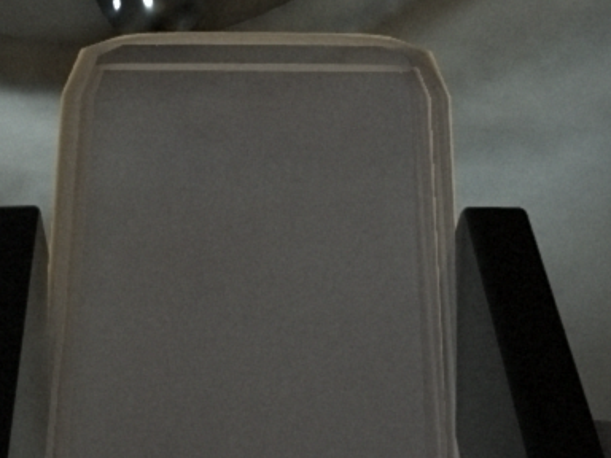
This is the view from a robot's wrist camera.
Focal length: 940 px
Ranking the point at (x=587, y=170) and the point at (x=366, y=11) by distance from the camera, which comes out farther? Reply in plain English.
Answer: The point at (x=366, y=11) is deeper.
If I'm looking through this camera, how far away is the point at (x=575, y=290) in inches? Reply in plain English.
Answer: I'd estimate 7.4 inches.
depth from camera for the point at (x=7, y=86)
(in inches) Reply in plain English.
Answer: Looks like 10.4 inches.
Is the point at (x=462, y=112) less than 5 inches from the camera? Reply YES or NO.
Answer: NO
